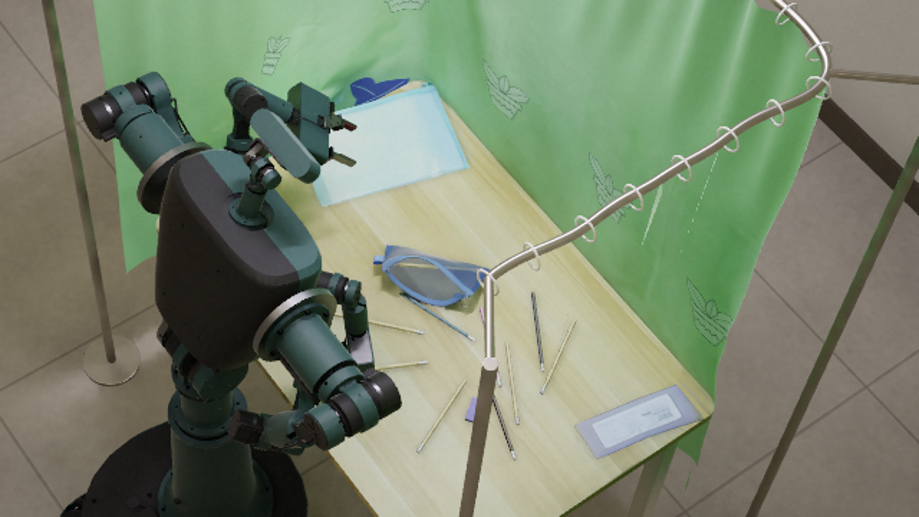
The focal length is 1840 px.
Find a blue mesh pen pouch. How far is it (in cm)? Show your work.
Pixel: (428, 280)
Endpoints: (382, 266), (476, 290)
Size in pixels = √((476 − 382)² + (290 − 266)²) = 97 px
Physical size ≈ 19.8 cm
Distance from the camera = focal length × physical size ÷ size in pixels = 1840 × 19.8 ÷ 97 = 375.6 cm
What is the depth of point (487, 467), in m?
3.58
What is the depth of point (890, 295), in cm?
476.0
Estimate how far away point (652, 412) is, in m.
3.66
